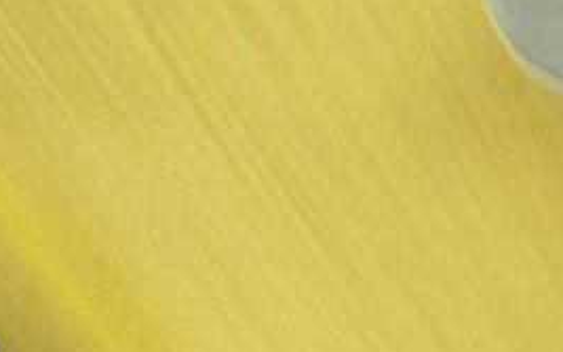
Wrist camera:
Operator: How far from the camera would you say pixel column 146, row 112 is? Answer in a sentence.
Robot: Seen from the camera, pixel column 146, row 112 lies at a depth of 15.8 inches.
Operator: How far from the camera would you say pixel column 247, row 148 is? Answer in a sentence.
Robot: Seen from the camera, pixel column 247, row 148 lies at a depth of 15.9 inches.
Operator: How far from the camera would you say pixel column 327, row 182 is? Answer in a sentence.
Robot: Seen from the camera, pixel column 327, row 182 lies at a depth of 16.1 inches.
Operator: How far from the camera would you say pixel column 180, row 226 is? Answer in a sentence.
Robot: Seen from the camera, pixel column 180, row 226 lies at a depth of 16.6 inches.
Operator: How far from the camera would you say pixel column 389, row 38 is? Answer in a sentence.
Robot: Seen from the camera, pixel column 389, row 38 lies at a depth of 15.0 inches.
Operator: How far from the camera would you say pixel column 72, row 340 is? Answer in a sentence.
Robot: Seen from the camera, pixel column 72, row 340 lies at a depth of 17.7 inches.
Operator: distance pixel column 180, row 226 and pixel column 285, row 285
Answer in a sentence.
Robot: distance from pixel column 180, row 226 to pixel column 285, row 285 is roughly 1.8 inches
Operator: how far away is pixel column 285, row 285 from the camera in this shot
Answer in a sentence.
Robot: From the viewpoint of this photo, pixel column 285, row 285 is 16.9 inches away.
